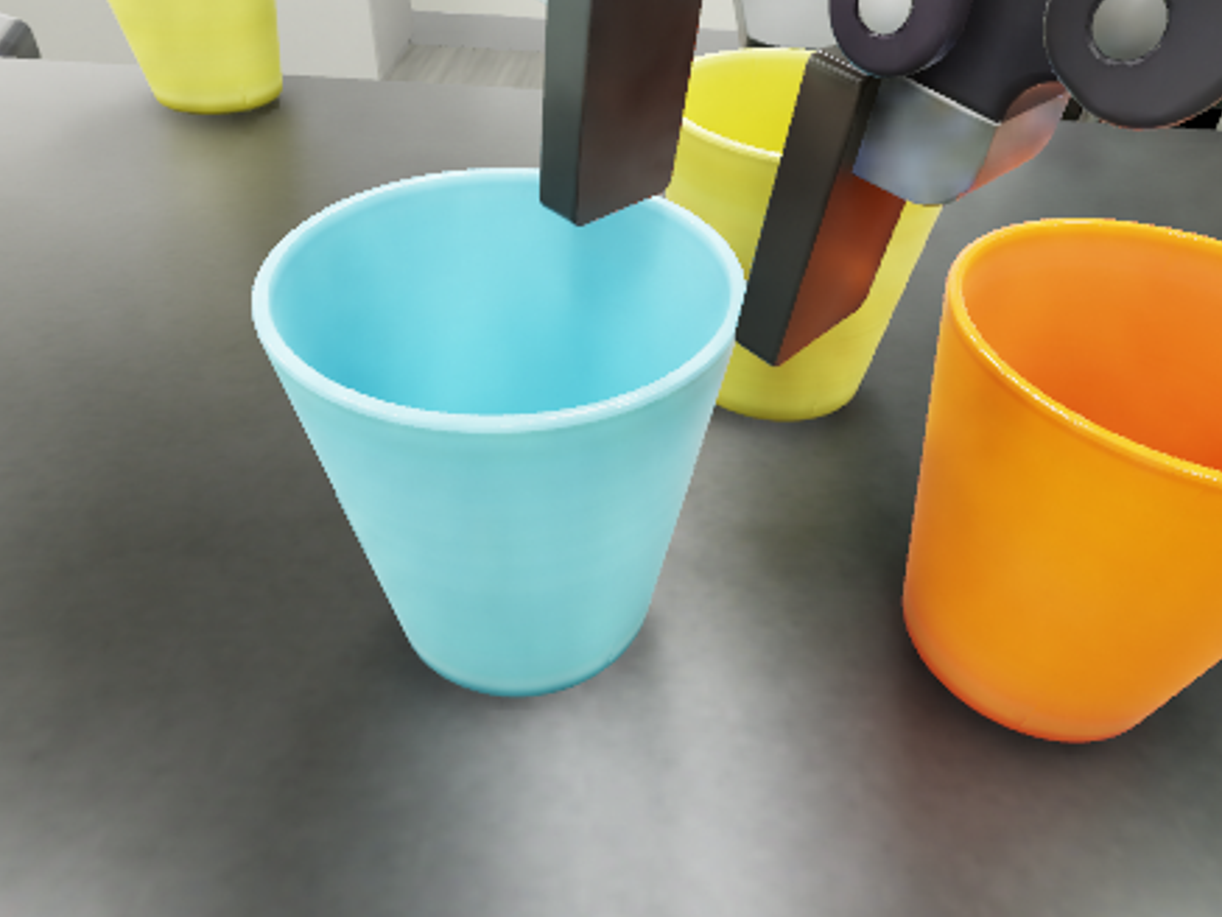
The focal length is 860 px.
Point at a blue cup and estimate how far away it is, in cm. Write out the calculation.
Location: (451, 306)
Opposite edges: (435, 173), (649, 603)
Span in pixels = √((649 - 435)² + (603 - 173)²) = 480 px
Physical span ≈ 9.3 cm
Distance from the camera = focal length × physical span / span in pixels = 860 × 9.3 / 480 = 16.7 cm
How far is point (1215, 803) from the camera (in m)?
0.167
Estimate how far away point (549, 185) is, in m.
0.118
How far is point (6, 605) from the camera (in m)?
0.184
